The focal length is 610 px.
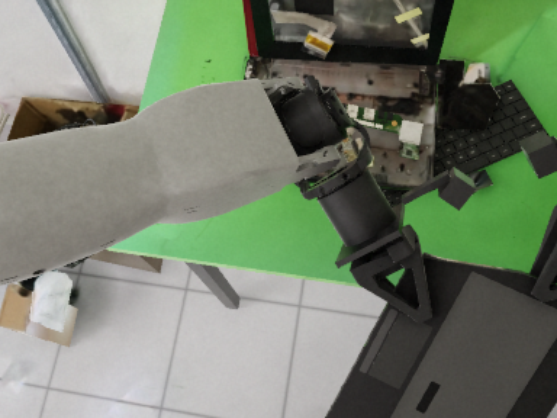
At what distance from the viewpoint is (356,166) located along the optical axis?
1.836 feet

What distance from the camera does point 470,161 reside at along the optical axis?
2.667ft

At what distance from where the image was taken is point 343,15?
80.2 cm

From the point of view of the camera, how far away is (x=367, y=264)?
0.571 metres

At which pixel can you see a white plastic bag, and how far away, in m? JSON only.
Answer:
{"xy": [54, 304], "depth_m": 1.236}

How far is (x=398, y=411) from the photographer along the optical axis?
2.083 ft

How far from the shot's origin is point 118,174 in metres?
0.457

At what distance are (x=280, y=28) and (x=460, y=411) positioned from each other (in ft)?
1.758

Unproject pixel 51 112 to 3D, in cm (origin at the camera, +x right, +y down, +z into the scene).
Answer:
(-55.8, -23.7, 149.3)

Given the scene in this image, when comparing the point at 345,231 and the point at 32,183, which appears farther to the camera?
the point at 345,231

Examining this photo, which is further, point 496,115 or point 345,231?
point 496,115

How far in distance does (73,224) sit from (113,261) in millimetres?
1164

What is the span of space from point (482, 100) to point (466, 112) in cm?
2.9

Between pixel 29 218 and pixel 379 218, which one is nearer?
pixel 29 218

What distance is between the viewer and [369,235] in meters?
0.564

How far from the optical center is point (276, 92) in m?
0.555

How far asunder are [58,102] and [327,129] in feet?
3.493

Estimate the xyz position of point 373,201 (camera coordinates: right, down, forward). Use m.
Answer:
(0.088, -0.007, 0.564)
